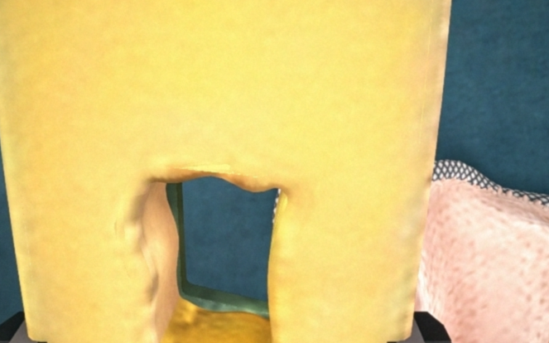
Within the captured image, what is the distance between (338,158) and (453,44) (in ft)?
0.689

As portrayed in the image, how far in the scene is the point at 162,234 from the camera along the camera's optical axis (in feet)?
0.381

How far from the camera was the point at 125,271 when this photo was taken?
0.340ft

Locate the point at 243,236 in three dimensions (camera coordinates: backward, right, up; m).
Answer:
(-0.290, -0.014, -0.031)

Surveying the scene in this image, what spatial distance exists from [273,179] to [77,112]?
32 millimetres

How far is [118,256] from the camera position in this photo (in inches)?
4.04

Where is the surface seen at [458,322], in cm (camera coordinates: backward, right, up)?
(-27.8, 8.3, -6.8)

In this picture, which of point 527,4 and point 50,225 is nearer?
point 50,225

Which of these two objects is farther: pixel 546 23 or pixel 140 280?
pixel 546 23

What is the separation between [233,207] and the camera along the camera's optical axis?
28.9 centimetres

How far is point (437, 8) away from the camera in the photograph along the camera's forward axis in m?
0.091

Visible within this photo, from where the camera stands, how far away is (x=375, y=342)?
0.109 metres

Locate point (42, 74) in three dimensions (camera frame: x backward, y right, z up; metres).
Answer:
(-0.093, -0.035, 0.015)

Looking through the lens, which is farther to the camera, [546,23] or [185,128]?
[546,23]

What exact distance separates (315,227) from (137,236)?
3.0 cm

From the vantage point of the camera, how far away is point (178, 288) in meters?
0.134

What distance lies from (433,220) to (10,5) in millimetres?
211

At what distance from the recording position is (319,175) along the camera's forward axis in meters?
0.099

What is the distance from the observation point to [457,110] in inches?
11.30

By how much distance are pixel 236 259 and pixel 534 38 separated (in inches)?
6.76

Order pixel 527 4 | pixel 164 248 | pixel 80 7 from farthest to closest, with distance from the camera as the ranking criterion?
pixel 527 4
pixel 164 248
pixel 80 7

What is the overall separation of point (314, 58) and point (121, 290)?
0.166 feet

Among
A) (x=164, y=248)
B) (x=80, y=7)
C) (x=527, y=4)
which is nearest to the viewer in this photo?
(x=80, y=7)
